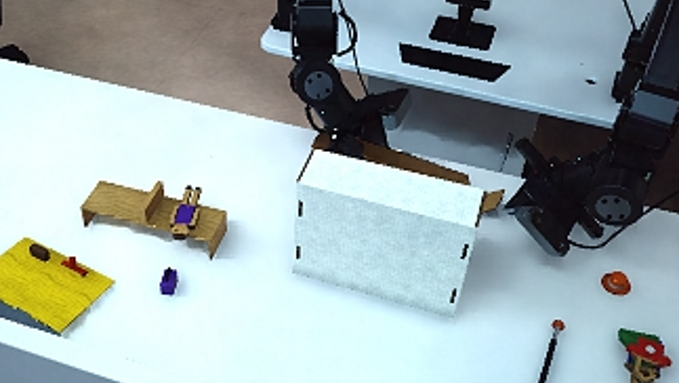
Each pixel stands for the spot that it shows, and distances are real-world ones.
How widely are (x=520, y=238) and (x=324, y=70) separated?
35.4 centimetres

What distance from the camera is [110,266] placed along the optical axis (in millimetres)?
1020

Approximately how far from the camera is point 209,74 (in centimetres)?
263.9

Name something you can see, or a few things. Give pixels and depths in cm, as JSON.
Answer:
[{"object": "box", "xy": [406, 226], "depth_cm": 92.3}, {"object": "shelf", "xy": [125, 205], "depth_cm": 105.1}]

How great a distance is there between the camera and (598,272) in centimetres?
108.0

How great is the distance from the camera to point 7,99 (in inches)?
49.73

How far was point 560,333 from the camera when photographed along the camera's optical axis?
3.284 ft

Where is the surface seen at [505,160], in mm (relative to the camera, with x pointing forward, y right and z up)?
(1653, 334, 63)

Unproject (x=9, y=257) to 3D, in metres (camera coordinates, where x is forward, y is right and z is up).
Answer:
(1.006, -0.435, -0.088)

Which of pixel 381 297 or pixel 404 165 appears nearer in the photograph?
pixel 381 297

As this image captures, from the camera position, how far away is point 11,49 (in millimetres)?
2510

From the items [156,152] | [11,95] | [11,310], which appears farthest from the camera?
[11,95]

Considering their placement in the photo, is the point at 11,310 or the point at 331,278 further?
the point at 331,278

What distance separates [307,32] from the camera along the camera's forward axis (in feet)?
3.541

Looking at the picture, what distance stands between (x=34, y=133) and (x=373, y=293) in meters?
0.598

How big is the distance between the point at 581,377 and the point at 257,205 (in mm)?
473

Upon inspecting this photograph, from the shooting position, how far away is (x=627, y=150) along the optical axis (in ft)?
3.164

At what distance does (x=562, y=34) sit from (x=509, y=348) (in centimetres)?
74.3
